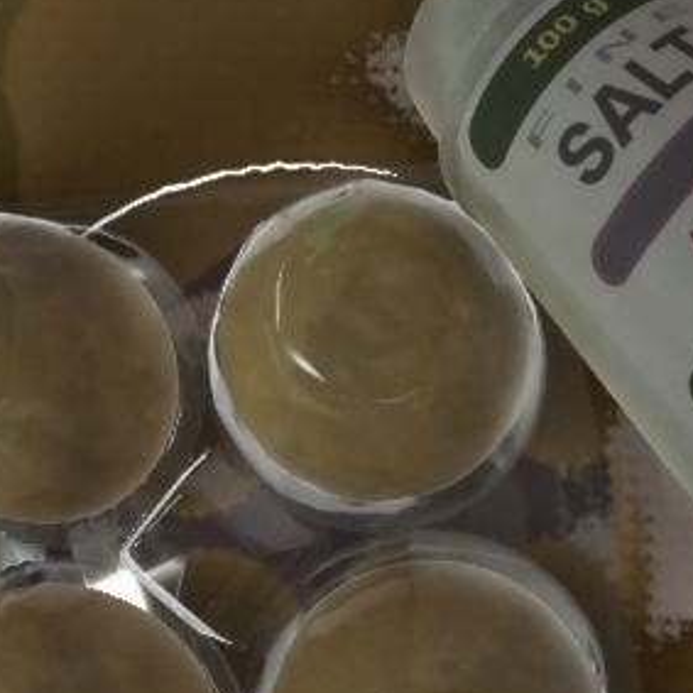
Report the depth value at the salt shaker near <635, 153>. roughly 5.2 centimeters
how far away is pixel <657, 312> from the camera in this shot roughly 5.1 centimeters
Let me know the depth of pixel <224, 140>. roughly 12.7 centimeters
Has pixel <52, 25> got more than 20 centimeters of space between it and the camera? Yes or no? no
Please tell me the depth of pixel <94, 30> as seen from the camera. roughly 10.7 centimeters
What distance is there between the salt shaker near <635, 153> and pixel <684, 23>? roughly 1.4 centimeters
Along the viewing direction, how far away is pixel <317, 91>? roughly 11.9 centimeters
